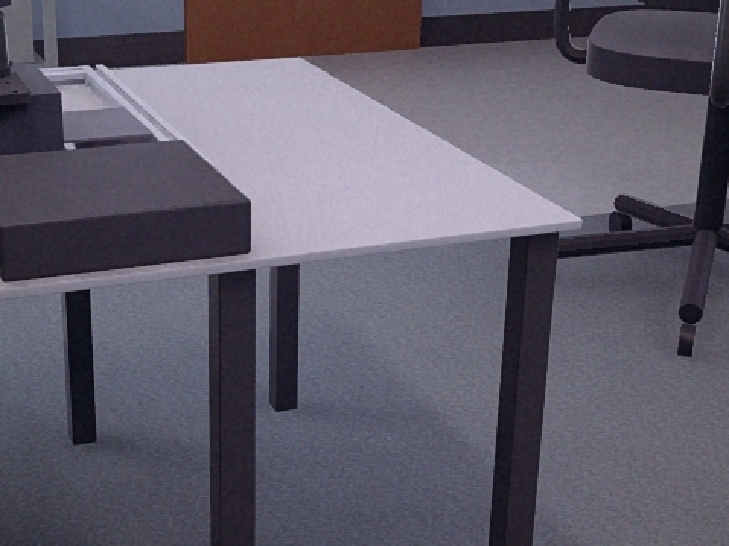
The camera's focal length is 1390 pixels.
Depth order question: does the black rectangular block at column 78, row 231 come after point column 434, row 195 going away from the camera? nope
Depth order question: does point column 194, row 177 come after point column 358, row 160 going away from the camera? nope
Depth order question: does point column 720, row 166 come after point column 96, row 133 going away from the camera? yep
